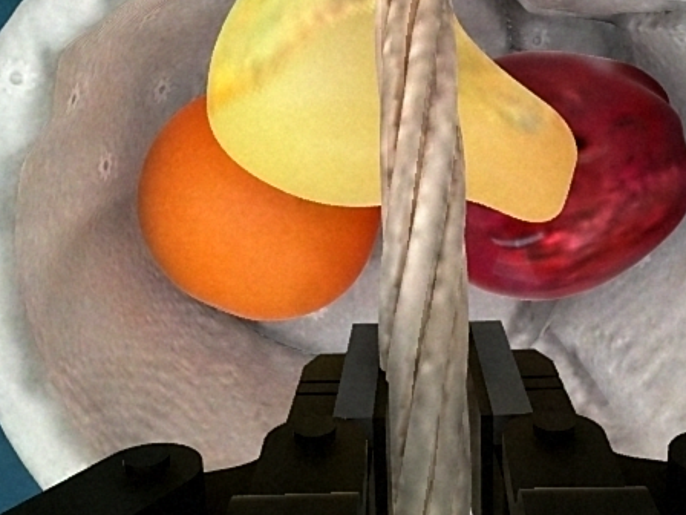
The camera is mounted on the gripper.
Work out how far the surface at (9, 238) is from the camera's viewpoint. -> Around 24.6 centimeters
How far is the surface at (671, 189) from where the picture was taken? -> Around 28.2 centimeters
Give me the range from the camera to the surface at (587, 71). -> Around 27.9 centimeters
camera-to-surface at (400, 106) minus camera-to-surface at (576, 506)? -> Around 4.6 centimeters
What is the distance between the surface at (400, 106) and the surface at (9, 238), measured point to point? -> Around 14.3 centimeters
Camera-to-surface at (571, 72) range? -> Around 27.7 centimeters
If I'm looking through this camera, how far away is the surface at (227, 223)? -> Around 27.6 centimeters
